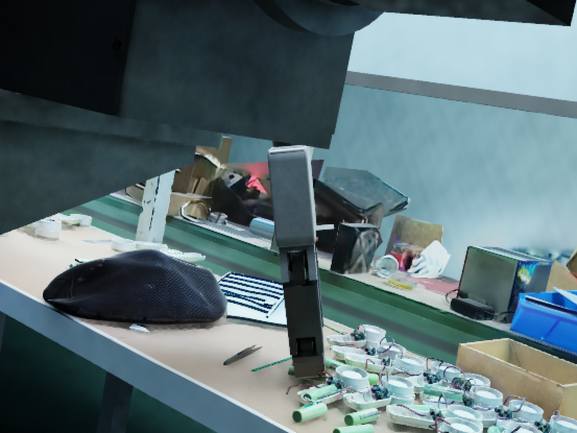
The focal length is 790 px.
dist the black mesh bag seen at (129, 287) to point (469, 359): 18.8in
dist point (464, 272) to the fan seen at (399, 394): 31.4in
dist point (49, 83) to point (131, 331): 27.5in
